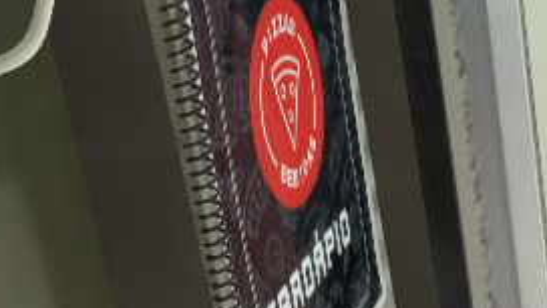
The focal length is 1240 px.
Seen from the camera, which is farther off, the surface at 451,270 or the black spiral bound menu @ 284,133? surface at 451,270
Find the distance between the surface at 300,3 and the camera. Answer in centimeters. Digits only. 62.7
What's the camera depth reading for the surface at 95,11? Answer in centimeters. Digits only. 84.5
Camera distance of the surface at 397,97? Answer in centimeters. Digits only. 80.1
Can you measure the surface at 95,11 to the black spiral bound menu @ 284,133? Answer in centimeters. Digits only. 29.2
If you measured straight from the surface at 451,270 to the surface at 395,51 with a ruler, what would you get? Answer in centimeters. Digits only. 15.1
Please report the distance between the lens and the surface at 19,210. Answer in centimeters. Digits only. 69.7
